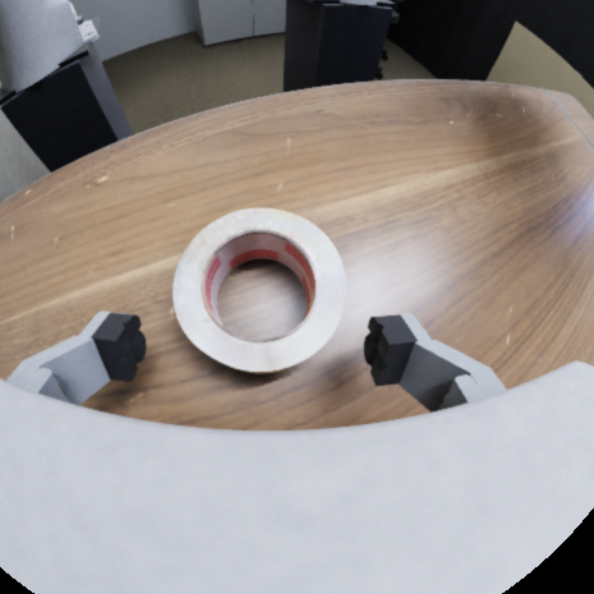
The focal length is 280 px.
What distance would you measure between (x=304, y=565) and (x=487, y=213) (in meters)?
0.207

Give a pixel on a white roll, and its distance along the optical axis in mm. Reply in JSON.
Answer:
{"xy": [213, 263], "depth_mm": 110}

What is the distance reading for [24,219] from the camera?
129mm

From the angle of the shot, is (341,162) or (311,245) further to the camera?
(341,162)

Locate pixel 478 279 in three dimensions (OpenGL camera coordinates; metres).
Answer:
(0.108, 0.007, -0.147)

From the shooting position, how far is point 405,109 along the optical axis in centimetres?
18.3

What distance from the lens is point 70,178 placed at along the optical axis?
14.1 cm

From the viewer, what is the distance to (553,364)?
0.136 metres

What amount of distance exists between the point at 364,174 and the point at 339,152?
0.022 m

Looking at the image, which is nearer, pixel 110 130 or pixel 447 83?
pixel 447 83

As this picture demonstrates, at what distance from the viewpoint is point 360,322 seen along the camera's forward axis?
13.4cm

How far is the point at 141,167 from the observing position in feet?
0.482

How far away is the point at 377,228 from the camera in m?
0.149

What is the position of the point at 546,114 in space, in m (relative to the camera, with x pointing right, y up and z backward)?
(0.364, 0.228, -0.231)

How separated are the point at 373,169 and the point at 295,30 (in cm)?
44.6

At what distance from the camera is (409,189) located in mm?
159

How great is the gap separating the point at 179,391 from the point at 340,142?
172 millimetres

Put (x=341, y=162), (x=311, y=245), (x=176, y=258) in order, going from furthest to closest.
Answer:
(x=341, y=162)
(x=176, y=258)
(x=311, y=245)
